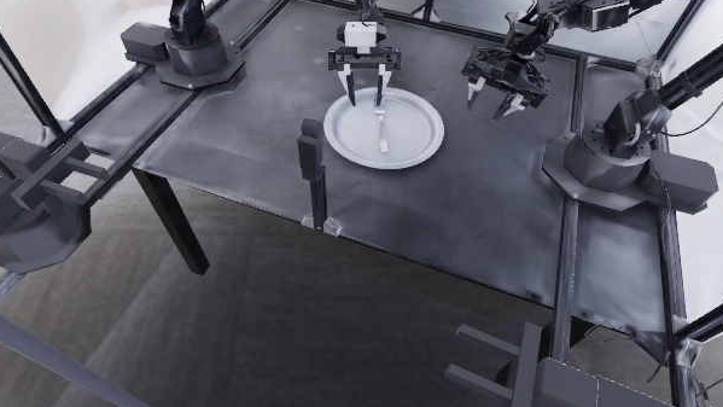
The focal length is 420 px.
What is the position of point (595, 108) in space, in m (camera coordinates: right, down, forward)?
(0.555, -0.227, 1.016)

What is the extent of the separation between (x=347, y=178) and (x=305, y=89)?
0.296 metres

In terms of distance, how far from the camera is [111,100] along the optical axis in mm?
963

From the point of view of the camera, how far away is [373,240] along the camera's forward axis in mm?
767

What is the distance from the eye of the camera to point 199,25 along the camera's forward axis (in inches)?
37.99

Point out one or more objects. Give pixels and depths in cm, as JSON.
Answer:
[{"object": "light grey plate", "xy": [410, 146], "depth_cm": 91.4}]

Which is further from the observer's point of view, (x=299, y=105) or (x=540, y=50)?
(x=299, y=105)

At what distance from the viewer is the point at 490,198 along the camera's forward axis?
837 millimetres

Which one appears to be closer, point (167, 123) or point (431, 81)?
point (167, 123)

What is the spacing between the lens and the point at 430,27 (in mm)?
1197

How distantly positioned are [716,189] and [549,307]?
382mm

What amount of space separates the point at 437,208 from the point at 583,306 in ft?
0.963

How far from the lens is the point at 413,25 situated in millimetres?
1207

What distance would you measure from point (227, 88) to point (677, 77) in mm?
895

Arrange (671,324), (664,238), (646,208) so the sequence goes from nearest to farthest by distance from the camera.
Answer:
(671,324)
(664,238)
(646,208)

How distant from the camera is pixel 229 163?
0.866 meters

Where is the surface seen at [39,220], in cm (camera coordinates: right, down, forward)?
(-51.6, 2.7, 66.6)

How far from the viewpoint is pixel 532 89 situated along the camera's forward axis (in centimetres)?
71.8
